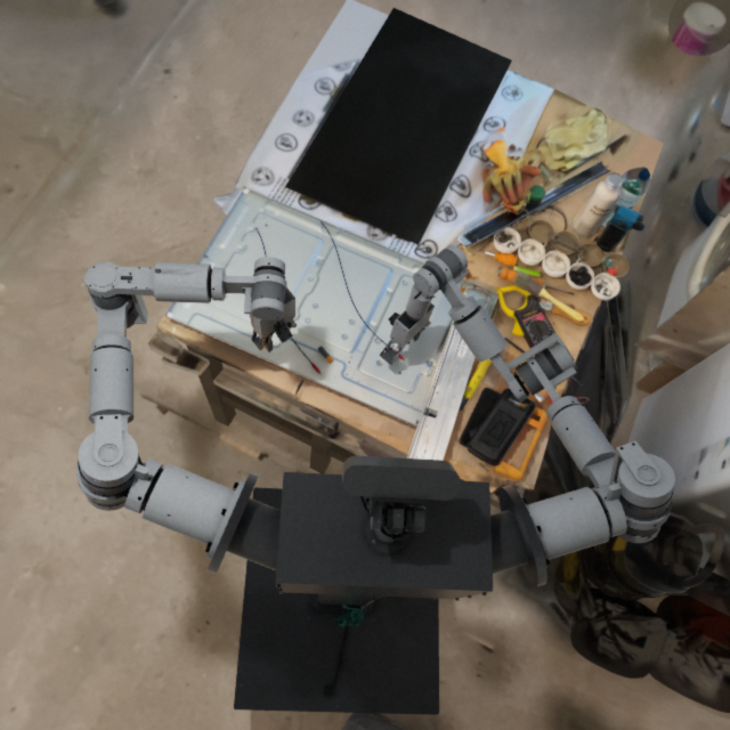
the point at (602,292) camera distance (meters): 1.86
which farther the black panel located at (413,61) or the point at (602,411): point at (602,411)
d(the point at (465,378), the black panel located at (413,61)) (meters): 1.06
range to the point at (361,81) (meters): 2.06
